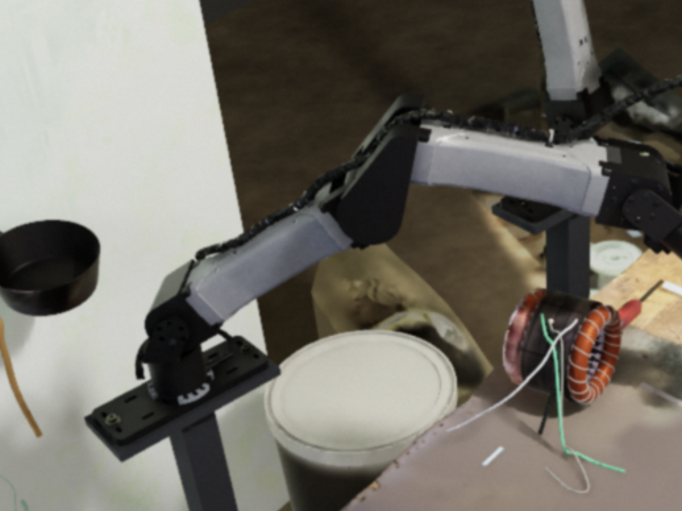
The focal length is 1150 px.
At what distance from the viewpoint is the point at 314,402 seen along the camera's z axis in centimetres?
168.4

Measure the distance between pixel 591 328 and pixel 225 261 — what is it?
1.243 ft

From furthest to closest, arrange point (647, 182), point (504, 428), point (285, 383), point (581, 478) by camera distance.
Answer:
point (285, 383)
point (504, 428)
point (581, 478)
point (647, 182)

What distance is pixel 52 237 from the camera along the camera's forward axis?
1477 mm

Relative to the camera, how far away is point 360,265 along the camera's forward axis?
91.76 inches

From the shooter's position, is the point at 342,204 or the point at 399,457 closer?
the point at 342,204

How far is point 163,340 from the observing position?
121.5cm

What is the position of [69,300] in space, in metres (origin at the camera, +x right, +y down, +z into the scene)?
(-0.327, 0.055, 1.388)

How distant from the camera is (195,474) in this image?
52.59 inches

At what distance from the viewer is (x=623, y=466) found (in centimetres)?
112.6

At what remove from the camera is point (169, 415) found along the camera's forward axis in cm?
126.0

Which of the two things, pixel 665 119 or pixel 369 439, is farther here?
pixel 665 119

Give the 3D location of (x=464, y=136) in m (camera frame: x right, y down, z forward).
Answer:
(0.114, -0.110, 1.064)

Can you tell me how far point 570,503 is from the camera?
3.585 feet

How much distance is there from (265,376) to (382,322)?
909 mm

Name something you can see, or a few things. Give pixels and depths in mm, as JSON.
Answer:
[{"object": "orange cord", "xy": [8, 365], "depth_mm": 1428}, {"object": "black round pot", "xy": [28, 282], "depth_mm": 1449}]

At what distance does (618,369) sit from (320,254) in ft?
1.20

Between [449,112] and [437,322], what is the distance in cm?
116.0
